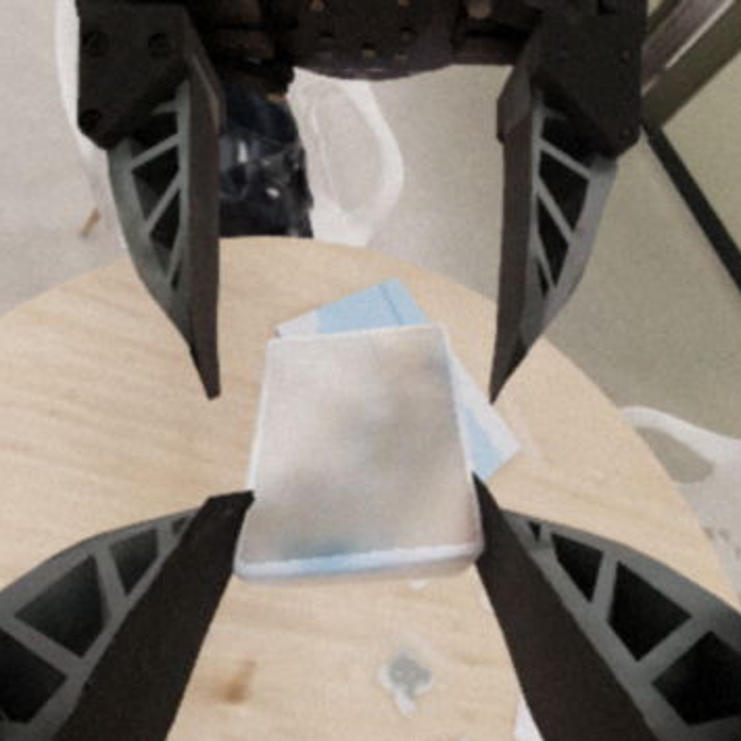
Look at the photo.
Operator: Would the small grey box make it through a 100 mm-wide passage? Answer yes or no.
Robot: Yes.
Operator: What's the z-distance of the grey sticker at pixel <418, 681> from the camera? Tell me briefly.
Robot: Roughly 425 mm from the viewpoint.
